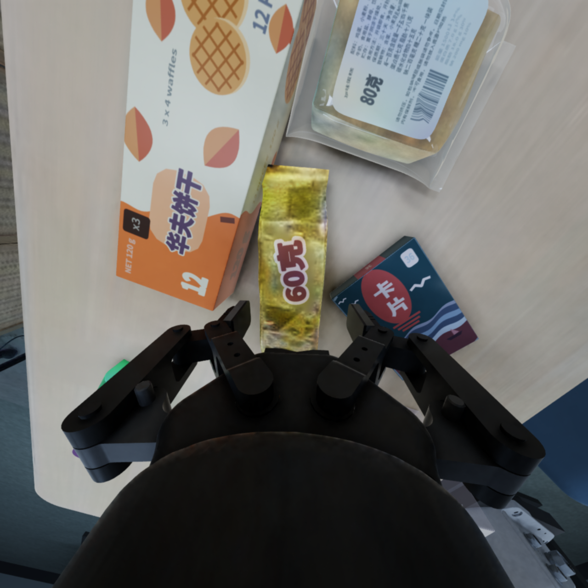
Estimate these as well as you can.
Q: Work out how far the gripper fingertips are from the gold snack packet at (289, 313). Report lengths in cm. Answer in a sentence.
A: I'd put it at 1.9 cm.
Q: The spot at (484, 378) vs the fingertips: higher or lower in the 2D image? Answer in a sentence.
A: In the 2D image, the spot at (484, 378) appears lower than the fingertips.
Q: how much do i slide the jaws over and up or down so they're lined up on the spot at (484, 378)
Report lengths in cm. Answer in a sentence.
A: 25.0 cm right and 12.5 cm down should do it.
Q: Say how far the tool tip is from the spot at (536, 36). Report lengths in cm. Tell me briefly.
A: approx 26.9 cm
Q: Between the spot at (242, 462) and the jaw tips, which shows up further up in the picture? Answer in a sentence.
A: The jaw tips are further up in the picture.
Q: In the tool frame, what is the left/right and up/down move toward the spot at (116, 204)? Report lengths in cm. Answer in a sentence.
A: In the tool frame, pointing the fingers straight at the spot at (116, 204) calls for a shift of 18.7 cm left and 8.8 cm up.
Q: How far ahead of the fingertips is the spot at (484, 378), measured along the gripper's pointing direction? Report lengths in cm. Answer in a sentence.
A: That'd be 6.2 cm.
